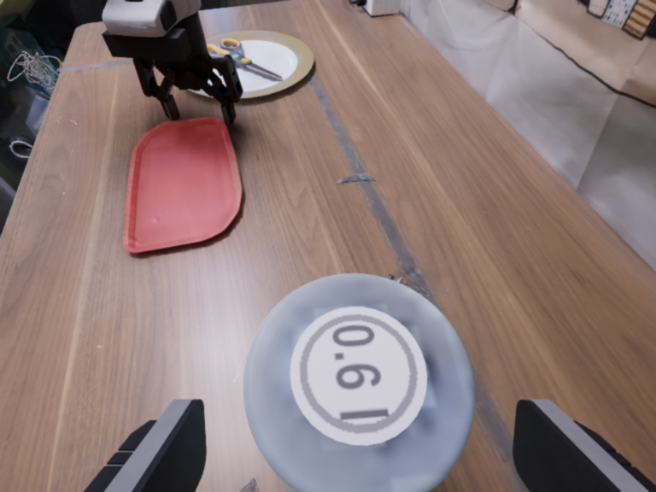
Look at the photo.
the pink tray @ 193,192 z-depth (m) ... 0.479
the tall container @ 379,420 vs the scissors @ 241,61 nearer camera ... tall container
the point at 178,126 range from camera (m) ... 0.567
